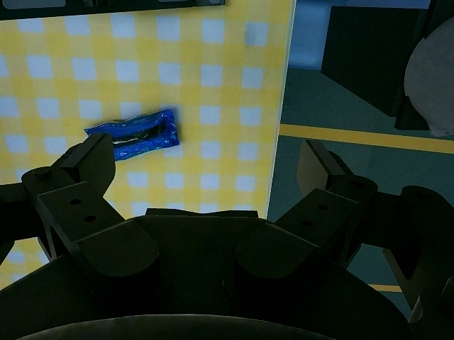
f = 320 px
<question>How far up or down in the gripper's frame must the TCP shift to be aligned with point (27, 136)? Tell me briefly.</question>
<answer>It's 100 mm down.</answer>
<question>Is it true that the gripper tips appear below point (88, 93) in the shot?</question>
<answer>Yes.</answer>
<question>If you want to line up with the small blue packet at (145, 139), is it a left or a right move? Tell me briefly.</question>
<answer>From what I can see, left.</answer>
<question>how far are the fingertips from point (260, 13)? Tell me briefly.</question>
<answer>Close to 304 mm.</answer>
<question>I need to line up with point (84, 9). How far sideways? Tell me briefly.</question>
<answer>105 mm left, more or less.</answer>
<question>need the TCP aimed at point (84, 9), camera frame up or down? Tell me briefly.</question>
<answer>Up, as the camera sees it.</answer>
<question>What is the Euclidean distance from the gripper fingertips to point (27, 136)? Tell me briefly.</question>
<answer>That's about 404 mm.</answer>
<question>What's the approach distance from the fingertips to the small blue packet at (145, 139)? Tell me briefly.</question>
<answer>Close to 256 mm.</answer>
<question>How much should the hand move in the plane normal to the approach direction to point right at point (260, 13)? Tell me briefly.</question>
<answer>Move 58 mm right and 56 mm up.</answer>
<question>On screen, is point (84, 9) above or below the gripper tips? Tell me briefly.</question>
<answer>In the image, point (84, 9) is above the gripper tips.</answer>
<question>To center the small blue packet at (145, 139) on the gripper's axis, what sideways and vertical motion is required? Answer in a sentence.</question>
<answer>It's 91 mm left and 94 mm down in the gripper's frame.</answer>
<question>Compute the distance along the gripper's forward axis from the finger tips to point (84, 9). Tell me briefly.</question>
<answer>Around 161 mm forward.</answer>
